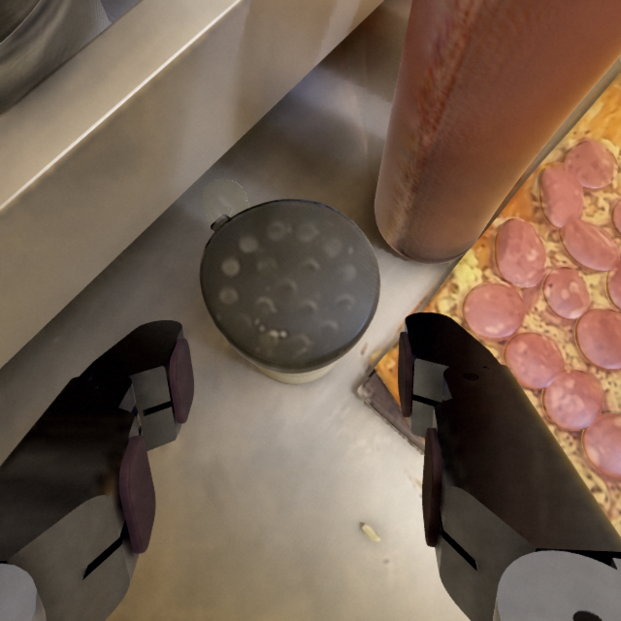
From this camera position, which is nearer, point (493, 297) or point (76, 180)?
point (76, 180)

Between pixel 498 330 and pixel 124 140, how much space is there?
22.3 centimetres

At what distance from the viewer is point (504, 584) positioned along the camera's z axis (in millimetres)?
82

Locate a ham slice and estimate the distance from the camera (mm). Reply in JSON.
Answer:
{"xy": [497, 317], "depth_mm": 277}

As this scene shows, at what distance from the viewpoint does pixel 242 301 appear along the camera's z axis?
0.636 feet

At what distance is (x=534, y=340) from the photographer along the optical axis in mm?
273

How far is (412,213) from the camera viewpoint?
0.251m

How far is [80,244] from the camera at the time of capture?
0.216m

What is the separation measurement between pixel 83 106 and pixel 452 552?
17.6cm

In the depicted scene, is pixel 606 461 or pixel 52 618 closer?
pixel 52 618

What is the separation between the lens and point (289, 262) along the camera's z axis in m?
0.197

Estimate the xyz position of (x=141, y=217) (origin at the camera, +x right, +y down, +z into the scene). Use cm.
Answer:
(-9.4, -5.1, 25.5)

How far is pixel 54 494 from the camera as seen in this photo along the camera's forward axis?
0.107 metres

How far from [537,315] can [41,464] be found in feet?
0.877

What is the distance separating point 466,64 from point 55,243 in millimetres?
174

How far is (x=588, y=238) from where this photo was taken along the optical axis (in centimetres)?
29.0

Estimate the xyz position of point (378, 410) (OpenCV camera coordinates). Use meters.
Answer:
(0.041, 0.060, 0.274)

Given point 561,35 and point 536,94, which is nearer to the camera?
point 561,35
